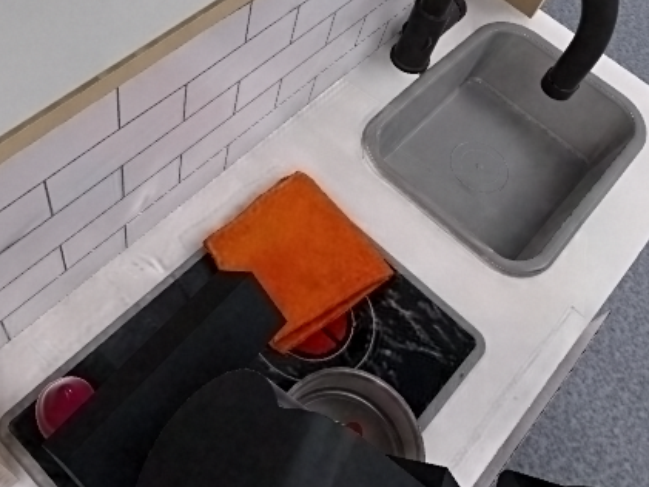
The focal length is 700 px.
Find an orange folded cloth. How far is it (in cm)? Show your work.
Location: (270, 235)
Opposite edges: (252, 201), (338, 317)
Span in the image = sqrt((338 - 252)**2 + (317 - 201)**2) = 144 px
True span ~ 10.5 cm
Distance from the camera = focal length * true span / span in the image = 700 * 10.5 / 144 = 51.0 cm
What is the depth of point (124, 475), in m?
0.23
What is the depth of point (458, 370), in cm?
48.9
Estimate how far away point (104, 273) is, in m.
0.49
